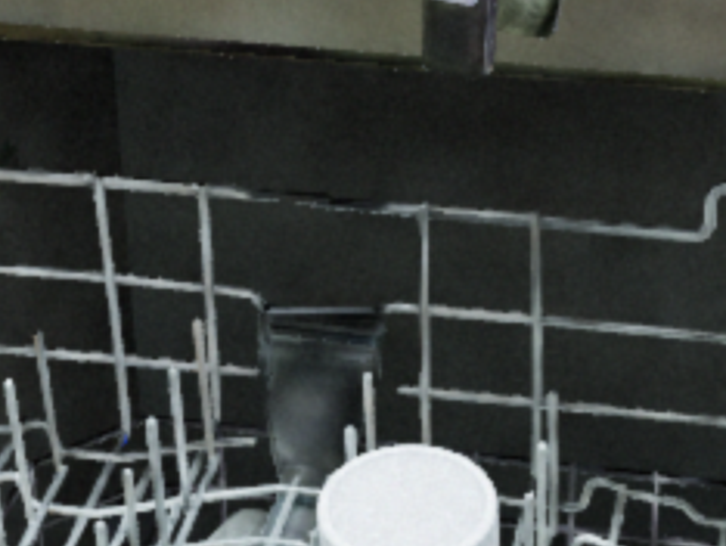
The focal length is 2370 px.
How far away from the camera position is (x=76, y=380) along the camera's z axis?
1.76 metres

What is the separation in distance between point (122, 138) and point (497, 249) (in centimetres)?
29.8

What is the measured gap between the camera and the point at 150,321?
6.189 ft

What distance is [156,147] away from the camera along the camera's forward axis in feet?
5.92

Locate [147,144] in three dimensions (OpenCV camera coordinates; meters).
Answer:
(-0.164, -0.098, 1.806)

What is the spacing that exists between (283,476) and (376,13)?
28.4 cm

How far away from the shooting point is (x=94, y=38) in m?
1.11

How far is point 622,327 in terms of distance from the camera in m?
1.19

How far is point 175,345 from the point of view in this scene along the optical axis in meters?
1.89

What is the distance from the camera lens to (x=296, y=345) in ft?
4.08

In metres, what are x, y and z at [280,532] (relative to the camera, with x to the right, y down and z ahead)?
(-0.041, 0.128, 1.163)

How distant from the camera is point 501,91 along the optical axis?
171.5cm

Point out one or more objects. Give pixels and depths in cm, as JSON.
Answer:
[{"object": "dishwasher rack", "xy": [336, 352], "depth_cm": 124.0}]
